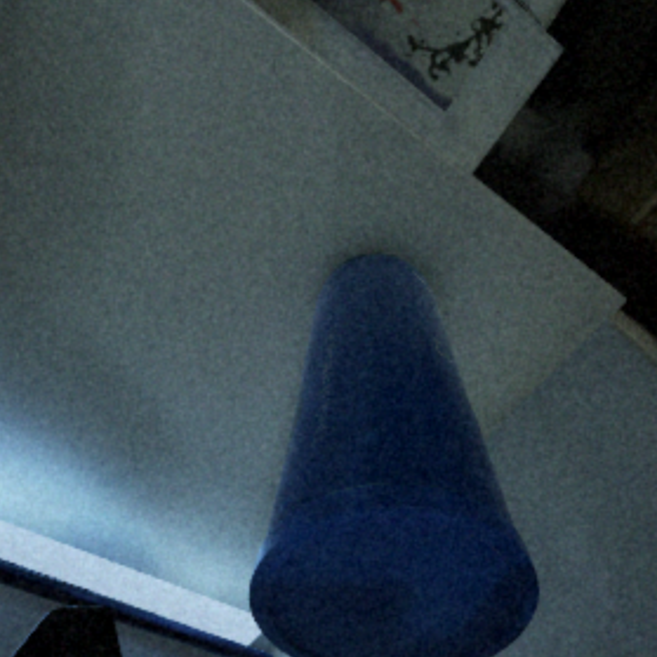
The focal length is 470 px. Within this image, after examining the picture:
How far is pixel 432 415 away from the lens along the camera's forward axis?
137 millimetres

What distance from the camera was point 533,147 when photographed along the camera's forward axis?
976 mm

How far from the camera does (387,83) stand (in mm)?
406

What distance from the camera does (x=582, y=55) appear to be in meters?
0.908

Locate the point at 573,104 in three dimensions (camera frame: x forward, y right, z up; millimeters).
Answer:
(940, 484, 422)

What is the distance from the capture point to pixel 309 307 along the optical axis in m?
0.305

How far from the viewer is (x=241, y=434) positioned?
0.352 m

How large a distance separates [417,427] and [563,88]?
40.44 inches

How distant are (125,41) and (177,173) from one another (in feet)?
0.197

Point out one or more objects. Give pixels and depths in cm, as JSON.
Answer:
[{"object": "picture card", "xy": [443, 38], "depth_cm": 38.8}, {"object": "blue cylindrical container", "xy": [403, 375], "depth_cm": 15.5}]

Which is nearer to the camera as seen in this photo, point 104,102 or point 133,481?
point 104,102

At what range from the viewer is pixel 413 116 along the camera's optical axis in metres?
0.414

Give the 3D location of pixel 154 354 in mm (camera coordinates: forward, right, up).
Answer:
(328, -115, -22)

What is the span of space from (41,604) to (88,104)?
0.368m

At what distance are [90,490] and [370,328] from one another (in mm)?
319

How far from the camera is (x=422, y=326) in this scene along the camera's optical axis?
19.9cm

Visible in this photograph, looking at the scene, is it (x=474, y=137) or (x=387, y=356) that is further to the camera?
(x=474, y=137)

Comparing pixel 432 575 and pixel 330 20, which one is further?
pixel 330 20
